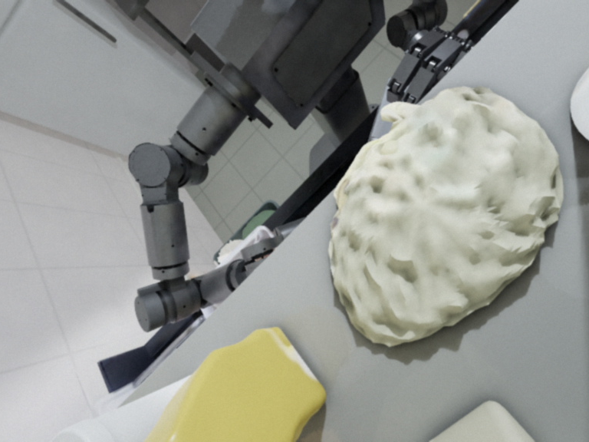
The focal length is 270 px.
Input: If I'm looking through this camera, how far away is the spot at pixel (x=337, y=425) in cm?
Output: 24.0
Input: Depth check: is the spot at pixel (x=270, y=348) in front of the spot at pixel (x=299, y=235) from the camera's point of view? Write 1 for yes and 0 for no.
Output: 1
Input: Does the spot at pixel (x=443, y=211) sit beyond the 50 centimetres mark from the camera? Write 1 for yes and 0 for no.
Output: 0
